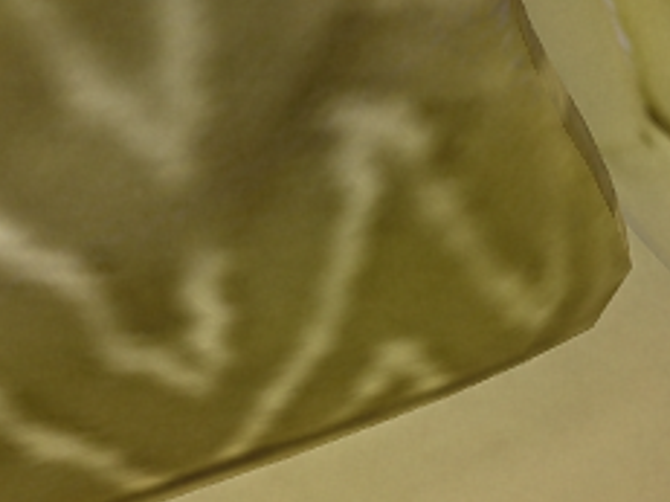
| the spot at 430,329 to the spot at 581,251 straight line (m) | 0.032 |
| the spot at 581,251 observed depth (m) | 0.256 |
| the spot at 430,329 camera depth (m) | 0.237 |
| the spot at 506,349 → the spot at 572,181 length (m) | 0.027 |
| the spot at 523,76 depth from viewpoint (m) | 0.242 |
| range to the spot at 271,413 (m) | 0.236 |
